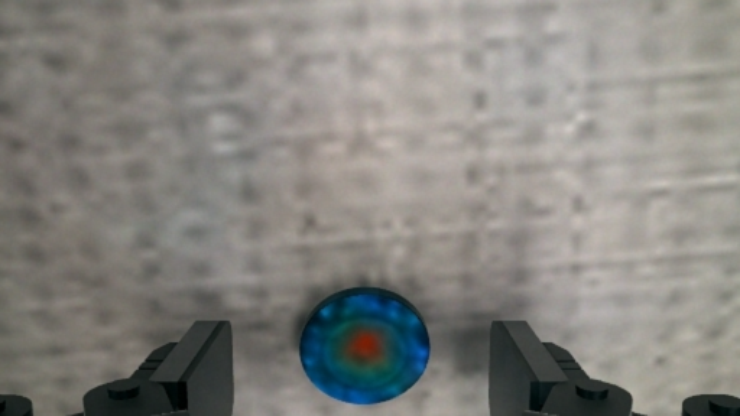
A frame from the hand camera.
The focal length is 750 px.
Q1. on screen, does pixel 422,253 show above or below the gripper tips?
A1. Above

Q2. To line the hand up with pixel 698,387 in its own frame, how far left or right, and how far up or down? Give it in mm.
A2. Right 79 millimeters and down 11 millimeters

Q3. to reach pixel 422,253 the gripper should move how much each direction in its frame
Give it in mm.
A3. Right 13 millimeters, up 24 millimeters and forward 5 millimeters

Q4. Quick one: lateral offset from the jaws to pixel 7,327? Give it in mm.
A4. Left 78 millimeters

